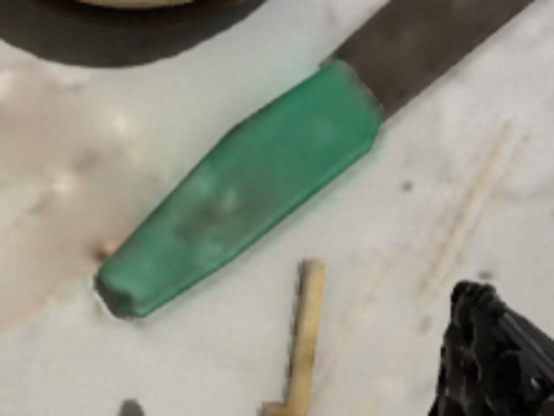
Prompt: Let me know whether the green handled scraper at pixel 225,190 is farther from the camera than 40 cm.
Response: No

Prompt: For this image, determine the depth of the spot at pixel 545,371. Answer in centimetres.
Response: 8.1 cm

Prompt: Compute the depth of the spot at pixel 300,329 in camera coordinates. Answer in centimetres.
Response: 24.7 cm

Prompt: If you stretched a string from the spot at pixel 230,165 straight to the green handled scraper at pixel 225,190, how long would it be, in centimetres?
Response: 0.7 cm

